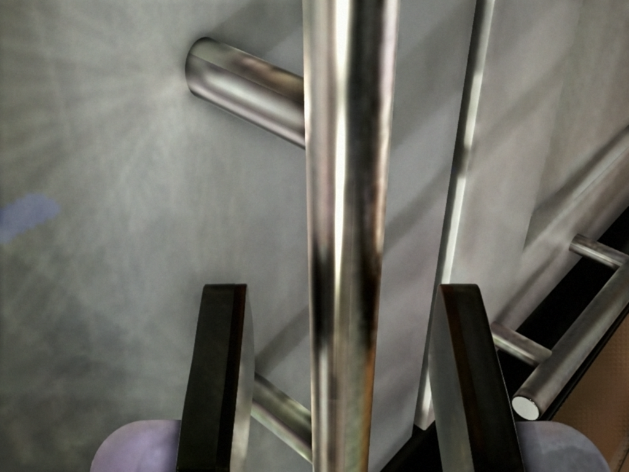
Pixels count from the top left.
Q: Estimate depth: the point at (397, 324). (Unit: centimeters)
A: roughly 20.9 centimeters
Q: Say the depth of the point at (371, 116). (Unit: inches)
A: roughly 3.2 inches
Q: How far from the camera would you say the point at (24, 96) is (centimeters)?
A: roughly 8.5 centimeters
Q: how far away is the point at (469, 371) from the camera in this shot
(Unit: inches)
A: roughly 3.9 inches
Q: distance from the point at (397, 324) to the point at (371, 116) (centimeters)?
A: roughly 13.4 centimeters
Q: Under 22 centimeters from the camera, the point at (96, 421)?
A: yes
